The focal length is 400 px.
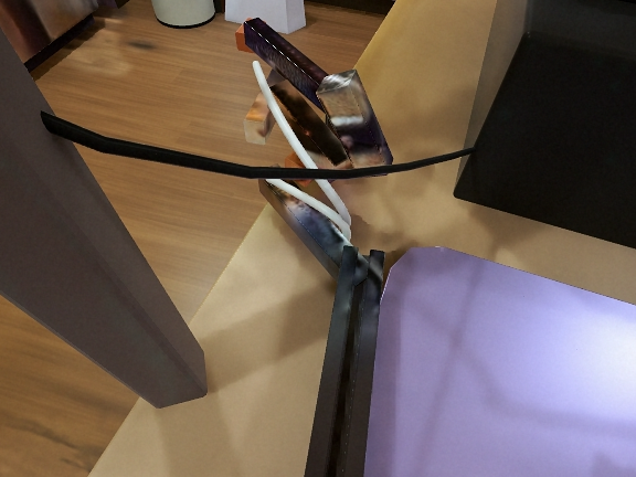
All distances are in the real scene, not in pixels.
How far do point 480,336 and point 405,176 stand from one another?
0.142 m

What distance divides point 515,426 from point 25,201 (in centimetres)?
22.6

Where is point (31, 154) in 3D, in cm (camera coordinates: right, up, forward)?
(-5.8, 1.7, 8.3)

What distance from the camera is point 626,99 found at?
0.206 m

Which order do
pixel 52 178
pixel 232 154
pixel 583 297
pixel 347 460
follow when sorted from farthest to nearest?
1. pixel 232 154
2. pixel 583 297
3. pixel 347 460
4. pixel 52 178

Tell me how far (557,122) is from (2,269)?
0.265 m

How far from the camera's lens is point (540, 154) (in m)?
0.249

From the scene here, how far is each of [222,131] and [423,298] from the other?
1344 mm

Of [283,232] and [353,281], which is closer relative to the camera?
[353,281]

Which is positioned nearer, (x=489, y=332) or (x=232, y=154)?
(x=489, y=332)

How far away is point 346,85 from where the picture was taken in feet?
0.709

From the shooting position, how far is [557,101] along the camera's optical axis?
220 mm

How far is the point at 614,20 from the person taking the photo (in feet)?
0.691

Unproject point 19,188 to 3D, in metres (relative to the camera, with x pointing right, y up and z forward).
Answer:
(-0.060, 0.010, 0.082)

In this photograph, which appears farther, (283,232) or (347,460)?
(283,232)

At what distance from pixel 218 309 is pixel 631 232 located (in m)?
0.286

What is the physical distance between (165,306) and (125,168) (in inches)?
52.18

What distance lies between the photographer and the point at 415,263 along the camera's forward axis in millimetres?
258

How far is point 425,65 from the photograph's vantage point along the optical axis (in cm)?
41.2

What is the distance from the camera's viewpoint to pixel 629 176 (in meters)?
0.238

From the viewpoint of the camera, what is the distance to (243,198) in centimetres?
127.0

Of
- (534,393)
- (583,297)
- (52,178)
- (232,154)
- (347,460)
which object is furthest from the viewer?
(232,154)

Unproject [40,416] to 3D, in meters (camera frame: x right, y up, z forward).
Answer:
(-0.602, -0.388, 0.890)
